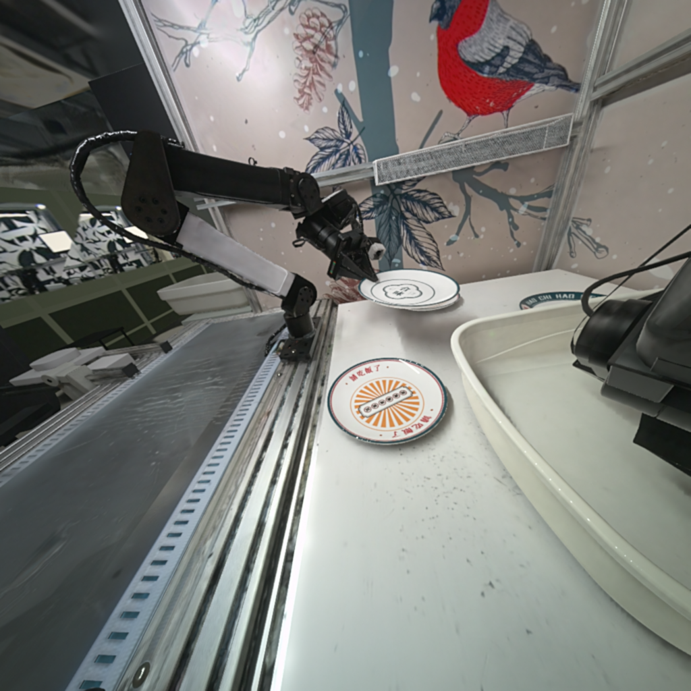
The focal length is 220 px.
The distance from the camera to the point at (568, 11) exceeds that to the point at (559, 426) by 216 mm.
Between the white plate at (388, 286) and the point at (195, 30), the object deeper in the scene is the point at (195, 30).
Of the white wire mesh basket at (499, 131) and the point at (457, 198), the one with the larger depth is the point at (457, 198).
